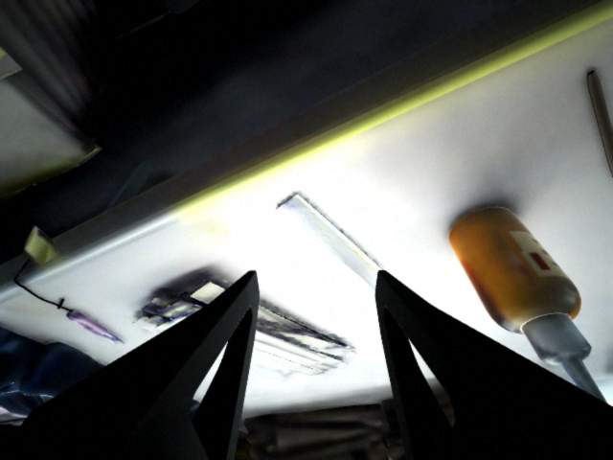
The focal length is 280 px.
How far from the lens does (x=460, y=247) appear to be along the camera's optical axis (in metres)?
0.279

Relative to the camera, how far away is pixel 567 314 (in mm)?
214

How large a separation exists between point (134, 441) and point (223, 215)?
0.249 meters

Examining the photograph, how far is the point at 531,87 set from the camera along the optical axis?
0.655 feet

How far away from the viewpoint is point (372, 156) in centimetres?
23.6

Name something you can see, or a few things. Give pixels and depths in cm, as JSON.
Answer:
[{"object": "yellow tag", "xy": [37, 241], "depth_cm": 32.2}, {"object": "orange glue bottle", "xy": [491, 233], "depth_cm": 25.5}, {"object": "long flat strip", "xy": [322, 232], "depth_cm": 29.5}]

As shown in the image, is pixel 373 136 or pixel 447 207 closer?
pixel 373 136

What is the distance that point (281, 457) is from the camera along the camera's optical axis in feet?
2.537

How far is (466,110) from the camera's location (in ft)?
0.690

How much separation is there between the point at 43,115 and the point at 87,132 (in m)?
0.040

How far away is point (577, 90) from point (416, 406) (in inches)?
9.86

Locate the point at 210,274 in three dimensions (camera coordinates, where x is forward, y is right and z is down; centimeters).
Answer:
(34.8, -11.9, 5.5)

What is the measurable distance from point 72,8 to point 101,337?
0.479 metres

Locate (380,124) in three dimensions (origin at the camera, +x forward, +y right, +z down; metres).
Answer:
(0.216, 0.057, -0.081)

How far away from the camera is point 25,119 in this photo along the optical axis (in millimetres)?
312

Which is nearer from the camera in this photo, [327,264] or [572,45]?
[572,45]

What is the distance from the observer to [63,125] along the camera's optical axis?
1.047ft

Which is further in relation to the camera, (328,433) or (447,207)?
(328,433)
